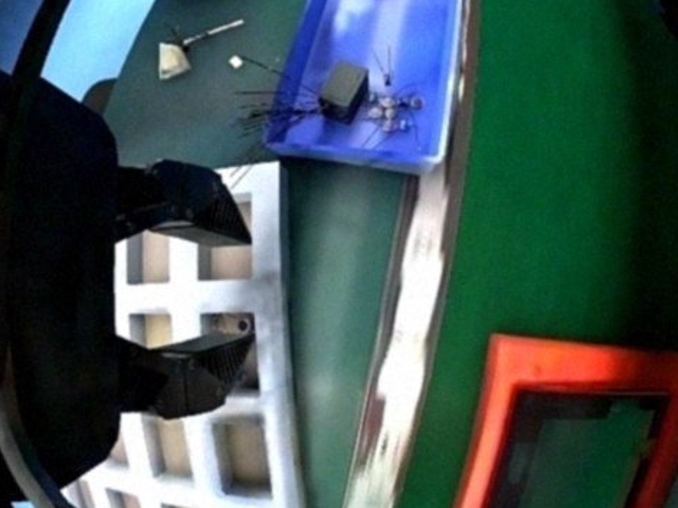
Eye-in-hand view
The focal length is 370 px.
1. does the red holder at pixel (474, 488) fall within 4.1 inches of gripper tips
nope
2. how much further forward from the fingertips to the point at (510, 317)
2.5 inches
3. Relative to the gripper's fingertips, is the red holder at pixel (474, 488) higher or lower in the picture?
lower
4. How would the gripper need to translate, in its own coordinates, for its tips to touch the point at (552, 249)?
right 8.6 inches, then up 1.2 inches, then forward 2.5 inches
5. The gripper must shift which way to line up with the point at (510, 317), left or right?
right
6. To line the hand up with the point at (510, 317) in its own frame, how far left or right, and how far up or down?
right 7.1 inches, then down 0.8 inches
